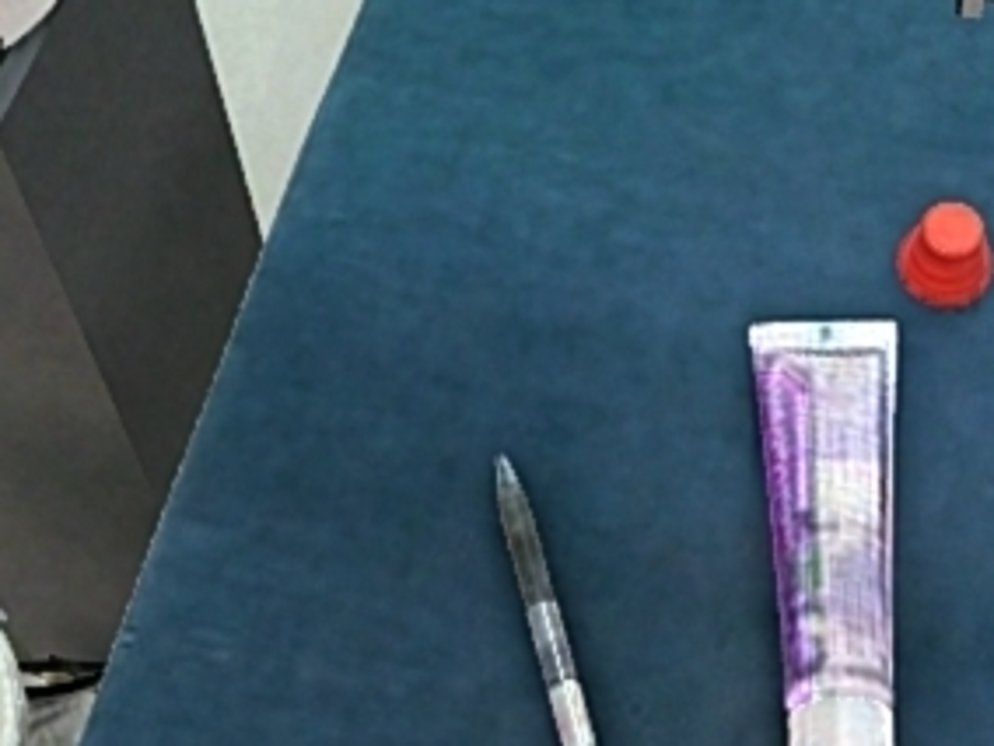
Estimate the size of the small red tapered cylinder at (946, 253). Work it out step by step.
Real size ~ 3.8 cm
Edge pixels: (946, 204), (946, 308)
Size in pixels = 308 - 204 = 104 px
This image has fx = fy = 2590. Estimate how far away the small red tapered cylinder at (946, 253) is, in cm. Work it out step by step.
Depth = focal length * real size / size in pixels = 2590 * 3.8 / 104 = 94.6 cm
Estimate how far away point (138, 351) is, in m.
1.146
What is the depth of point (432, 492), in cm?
86.4
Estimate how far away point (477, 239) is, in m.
0.914
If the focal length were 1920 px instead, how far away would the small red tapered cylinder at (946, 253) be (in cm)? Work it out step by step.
Depth = focal length * real size / size in pixels = 1920 * 3.8 / 104 = 70.2 cm
